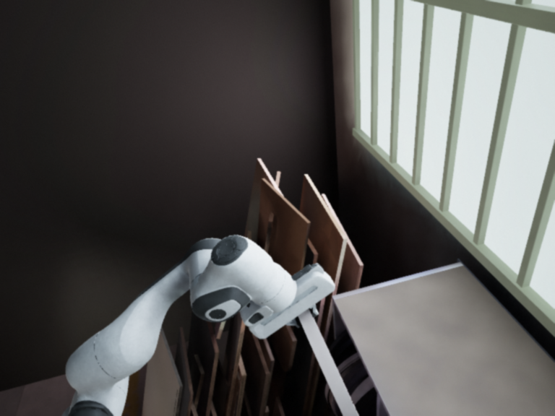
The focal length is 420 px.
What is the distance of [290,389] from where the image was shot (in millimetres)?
2264

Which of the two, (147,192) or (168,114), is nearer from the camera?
(168,114)

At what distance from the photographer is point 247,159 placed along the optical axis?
2.562 m

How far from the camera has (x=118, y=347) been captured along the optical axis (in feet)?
2.672

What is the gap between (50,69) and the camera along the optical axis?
205.9 centimetres

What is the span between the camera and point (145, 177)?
8.098ft

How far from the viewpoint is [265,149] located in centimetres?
255.4

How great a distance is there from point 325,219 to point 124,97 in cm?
129.5

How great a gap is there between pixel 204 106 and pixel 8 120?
99.0 cm

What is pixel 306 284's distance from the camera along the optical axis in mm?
845

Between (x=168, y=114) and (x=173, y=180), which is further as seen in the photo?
(x=173, y=180)

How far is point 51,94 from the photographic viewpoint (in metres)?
2.118

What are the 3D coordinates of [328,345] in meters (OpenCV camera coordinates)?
(0.244, 0.658, 2.007)

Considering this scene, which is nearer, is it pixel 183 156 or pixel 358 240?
pixel 183 156

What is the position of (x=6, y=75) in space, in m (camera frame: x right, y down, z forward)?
(-1.311, -0.641, 2.028)

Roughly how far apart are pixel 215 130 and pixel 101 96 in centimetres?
62.1

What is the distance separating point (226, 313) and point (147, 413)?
6.169ft
